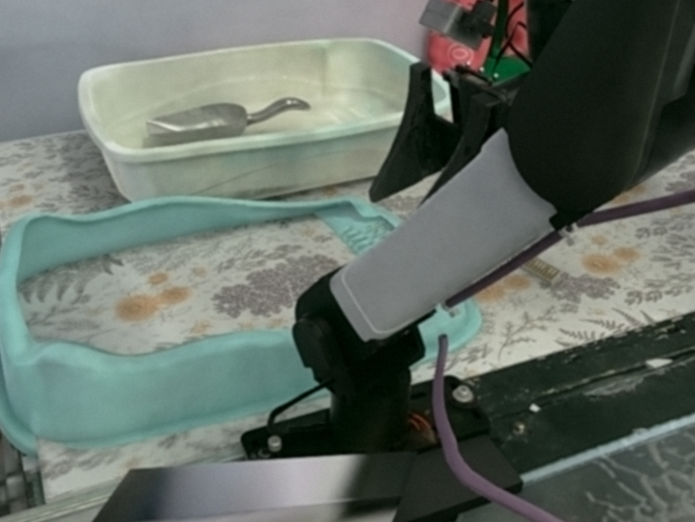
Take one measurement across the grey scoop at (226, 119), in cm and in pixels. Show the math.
Physical span ≈ 23.5 cm
Edges: (148, 130), (311, 109)
Apparent span = √((311 - 148)² + (130 - 109)²) = 164 px
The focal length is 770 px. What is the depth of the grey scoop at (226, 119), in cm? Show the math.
Distance from the camera = focal length · physical span / apparent span = 770 · 23.5 / 164 = 110.3 cm
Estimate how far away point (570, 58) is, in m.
0.310
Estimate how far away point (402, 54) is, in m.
1.132
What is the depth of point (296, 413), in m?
0.674
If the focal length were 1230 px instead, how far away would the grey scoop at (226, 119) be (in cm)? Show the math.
Distance from the camera = focal length · physical span / apparent span = 1230 · 23.5 / 164 = 176.2 cm
